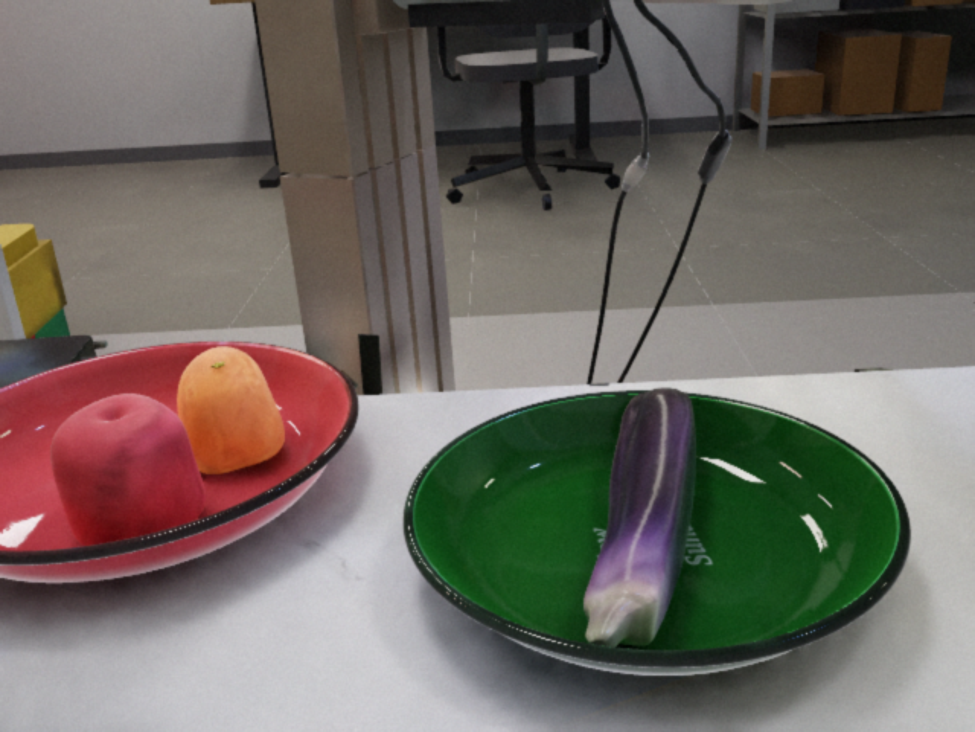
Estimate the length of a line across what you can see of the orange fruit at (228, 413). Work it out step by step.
Actual size ≈ 6.9 cm
Opposite edges: (205, 352), (248, 466)
Apparent size = √((248 − 205)² + (466 − 352)²) = 122 px
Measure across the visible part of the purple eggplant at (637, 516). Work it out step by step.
Actual size ≈ 3.6 cm
Opposite edges: (609, 511), (688, 527)
Apparent size = √((688 − 609)² + (527 − 511)²) = 81 px
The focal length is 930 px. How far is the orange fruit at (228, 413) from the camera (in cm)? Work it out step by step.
Depth = focal length × actual size ÷ apparent size = 930 × 6.9 ÷ 122 = 52.6 cm
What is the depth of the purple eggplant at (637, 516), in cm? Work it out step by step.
Depth = focal length × actual size ÷ apparent size = 930 × 3.6 ÷ 81 = 41.3 cm
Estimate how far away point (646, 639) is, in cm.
36.1
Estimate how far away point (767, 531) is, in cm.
44.5
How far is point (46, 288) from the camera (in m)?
1.963
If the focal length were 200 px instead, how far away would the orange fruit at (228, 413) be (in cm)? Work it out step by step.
Depth = focal length × actual size ÷ apparent size = 200 × 6.9 ÷ 122 = 11.3 cm
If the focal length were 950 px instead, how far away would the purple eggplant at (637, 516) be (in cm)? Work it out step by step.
Depth = focal length × actual size ÷ apparent size = 950 × 3.6 ÷ 81 = 42.2 cm
